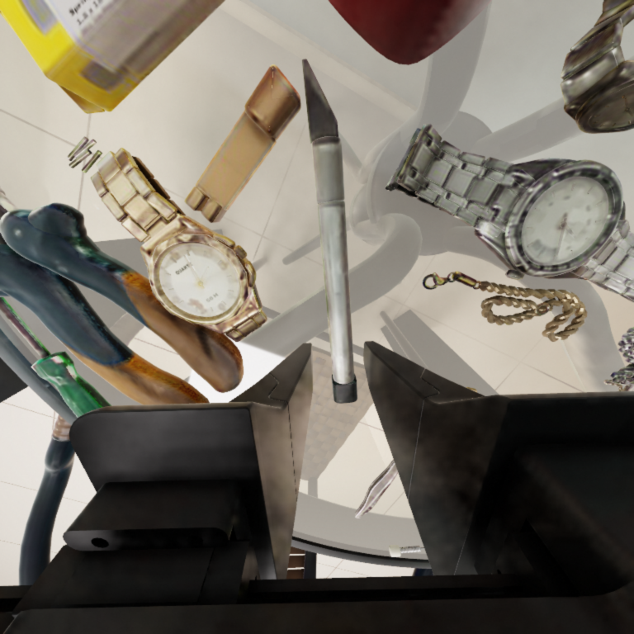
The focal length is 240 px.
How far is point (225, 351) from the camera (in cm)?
12.9
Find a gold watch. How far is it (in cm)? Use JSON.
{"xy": [190, 279], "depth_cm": 11.2}
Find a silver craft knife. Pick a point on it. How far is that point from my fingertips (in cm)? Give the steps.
Where the fingertips would meet: pixel (338, 353), depth ≈ 11.2 cm
Silver craft knife: pixel (333, 234), depth ≈ 10.9 cm
Ahead = object depth - fingertip depth = 10.9 - 11.2 = -0.3 cm
Right of the fingertips ≈ -0.2 cm
Down from the fingertips ≈ -5.4 cm
Total distance = √(ahead² + right² + down²) = √((-0.3)² + (-0.2)² + (-5.4)²) = 5.4 cm
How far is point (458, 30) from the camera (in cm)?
8.9
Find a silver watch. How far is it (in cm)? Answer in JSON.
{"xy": [535, 229], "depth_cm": 10.1}
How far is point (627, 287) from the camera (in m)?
0.120
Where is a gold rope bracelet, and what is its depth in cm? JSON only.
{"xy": [510, 290], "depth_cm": 12.8}
